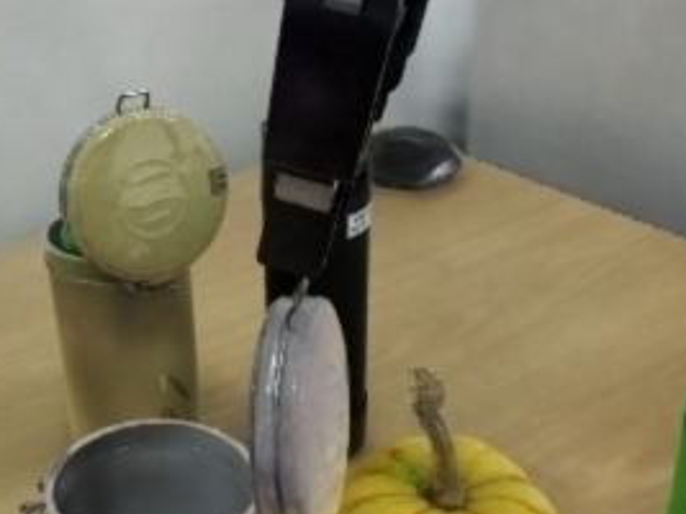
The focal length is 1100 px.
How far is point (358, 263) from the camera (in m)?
0.641
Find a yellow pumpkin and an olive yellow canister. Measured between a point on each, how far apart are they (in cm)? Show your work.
Yellow pumpkin: at (471, 507), depth ~ 56.6 cm
Olive yellow canister: at (145, 222), depth ~ 59.3 cm
Gap in the image plane ~ 22.7 cm
Depth gap = 59.3 - 56.6 = 2.7 cm
Total distance = sqrt(gap in the image plane**2 + depth gap**2) = sqrt(22.7**2 + 2.7**2) = 22.9 cm
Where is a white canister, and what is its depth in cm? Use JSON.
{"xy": [150, 499], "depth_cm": 51.1}
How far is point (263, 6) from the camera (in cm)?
118.8
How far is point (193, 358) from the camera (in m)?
0.706
